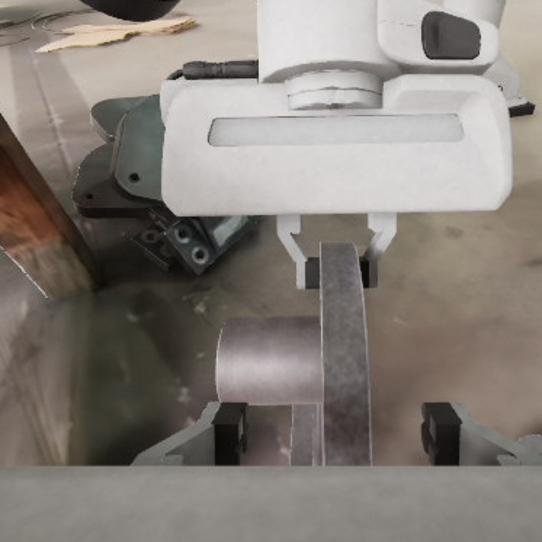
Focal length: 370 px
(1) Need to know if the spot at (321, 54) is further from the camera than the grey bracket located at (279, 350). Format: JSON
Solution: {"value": false}
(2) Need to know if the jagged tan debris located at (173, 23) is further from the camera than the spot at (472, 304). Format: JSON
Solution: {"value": true}
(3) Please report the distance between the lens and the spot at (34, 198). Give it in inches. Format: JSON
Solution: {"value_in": 14.8}
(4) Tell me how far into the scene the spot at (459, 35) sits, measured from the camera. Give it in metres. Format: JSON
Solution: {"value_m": 0.161}
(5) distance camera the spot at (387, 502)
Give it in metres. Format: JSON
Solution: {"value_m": 0.084}
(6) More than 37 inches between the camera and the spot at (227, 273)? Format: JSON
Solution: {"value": false}
